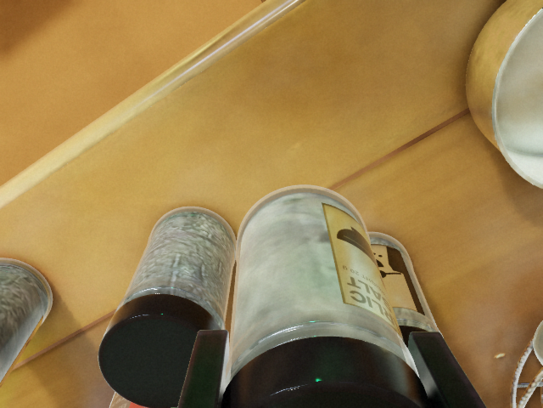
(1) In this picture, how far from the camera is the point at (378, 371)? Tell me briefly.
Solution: Roughly 3.9 inches from the viewpoint.
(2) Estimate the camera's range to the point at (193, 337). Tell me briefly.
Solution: The point at (193, 337) sits about 7.6 inches away.
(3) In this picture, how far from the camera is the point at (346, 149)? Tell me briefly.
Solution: About 10.1 inches from the camera.
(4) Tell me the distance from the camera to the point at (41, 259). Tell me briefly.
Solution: Looks like 11.2 inches.
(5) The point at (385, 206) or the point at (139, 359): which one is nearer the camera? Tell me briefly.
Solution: the point at (139, 359)
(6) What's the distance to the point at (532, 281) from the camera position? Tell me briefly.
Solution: The point at (532, 281) sits about 11.3 inches away.
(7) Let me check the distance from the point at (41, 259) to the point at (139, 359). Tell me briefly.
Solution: Approximately 4.6 inches.
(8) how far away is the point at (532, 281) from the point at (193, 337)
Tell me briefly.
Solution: Around 7.5 inches, point to point.
